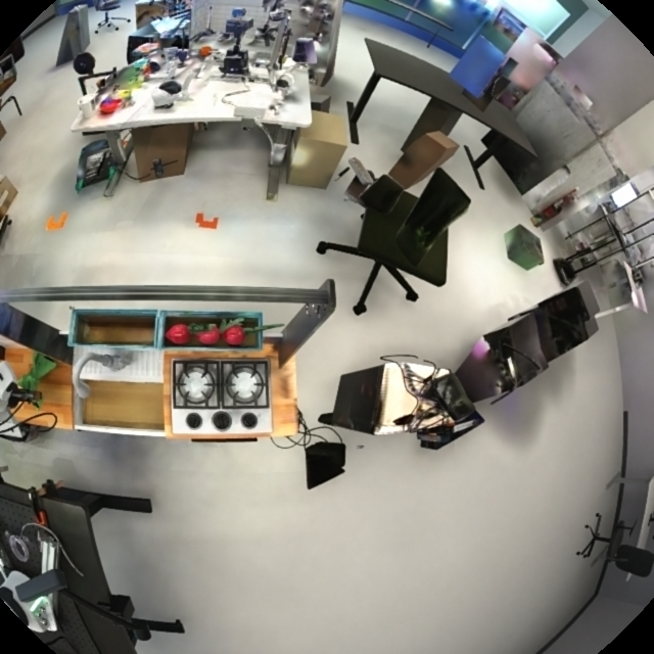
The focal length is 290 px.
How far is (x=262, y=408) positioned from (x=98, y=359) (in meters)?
0.47

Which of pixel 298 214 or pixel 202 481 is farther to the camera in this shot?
pixel 298 214

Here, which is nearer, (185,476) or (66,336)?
(66,336)

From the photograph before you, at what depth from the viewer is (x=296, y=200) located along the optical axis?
1697 mm

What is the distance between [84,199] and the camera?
1271 millimetres

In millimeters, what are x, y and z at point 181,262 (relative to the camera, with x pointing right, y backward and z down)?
(-773, -1396, -345)

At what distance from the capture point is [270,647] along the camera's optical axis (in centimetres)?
95.7

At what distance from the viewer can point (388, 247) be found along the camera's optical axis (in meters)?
1.25

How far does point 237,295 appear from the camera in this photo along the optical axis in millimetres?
369

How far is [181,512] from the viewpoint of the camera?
109.8 cm

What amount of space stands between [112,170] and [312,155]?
4.219ft

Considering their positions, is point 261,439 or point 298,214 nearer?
point 261,439

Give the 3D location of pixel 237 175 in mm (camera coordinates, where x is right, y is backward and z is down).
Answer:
(-565, -1621, -960)

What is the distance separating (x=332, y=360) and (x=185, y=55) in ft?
6.19

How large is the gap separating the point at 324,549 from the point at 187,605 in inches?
33.98

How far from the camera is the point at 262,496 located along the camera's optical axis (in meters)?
1.24

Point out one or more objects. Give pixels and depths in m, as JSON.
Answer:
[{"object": "toy radish", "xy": [216, 335], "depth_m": 0.677}, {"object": "teal planter box", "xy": [93, 323], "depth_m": 0.622}, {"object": "toy stove", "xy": [243, 377], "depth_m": 0.804}, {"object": "grey toy faucet", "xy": [83, 391], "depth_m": 0.535}]

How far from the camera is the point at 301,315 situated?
1.849ft
